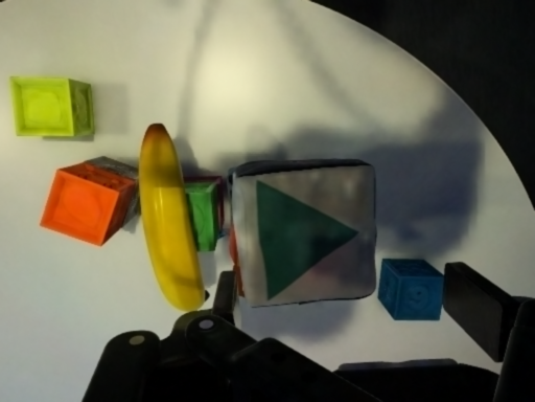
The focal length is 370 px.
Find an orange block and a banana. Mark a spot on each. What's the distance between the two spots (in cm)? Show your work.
Orange block: pixel (89, 208), depth ≈ 32.0 cm
Banana: pixel (186, 277), depth ≈ 30.7 cm
Offset in the image plane ≈ 10.4 cm
Depth offset = 32.0 − 30.7 = 1.3 cm
Straight-line distance = √(offset in the image plane² + depth offset²) = √(10.4² + 1.3²) = 10.5 cm
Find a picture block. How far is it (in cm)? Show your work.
Location: (325, 221)
Opposite edges: (303, 160), (306, 303)
Size in pixels = √((306 − 303)² + (303 − 160)²) = 143 px
Actual size ≈ 8.0 cm
Distance = focal length × actual size / size in pixels = 370 × 8.0 / 143 = 20.7 cm
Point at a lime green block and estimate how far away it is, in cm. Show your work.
Location: (30, 104)
Opposite edges: (52, 77), (52, 136)
Size in pixels = 136 − 77 = 59 px
Actual size ≈ 5.4 cm
Distance = focal length × actual size / size in pixels = 370 × 5.4 / 59 = 33.9 cm
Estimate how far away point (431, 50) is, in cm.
112.7
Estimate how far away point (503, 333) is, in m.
0.120
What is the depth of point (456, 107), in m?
0.429
